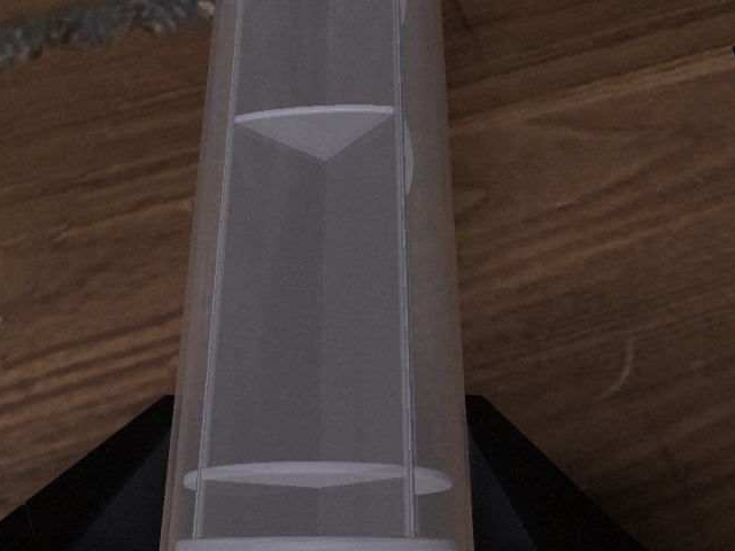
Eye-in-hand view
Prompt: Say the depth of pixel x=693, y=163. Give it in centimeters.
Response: 22.0 cm.

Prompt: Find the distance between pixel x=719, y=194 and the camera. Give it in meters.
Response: 0.215 m.

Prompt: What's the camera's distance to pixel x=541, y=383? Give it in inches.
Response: 7.6 in.

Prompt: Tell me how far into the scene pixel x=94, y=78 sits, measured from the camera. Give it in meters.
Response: 0.233 m.

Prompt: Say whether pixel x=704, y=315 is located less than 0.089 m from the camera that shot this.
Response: No.

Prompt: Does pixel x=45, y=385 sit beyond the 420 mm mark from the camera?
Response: No.

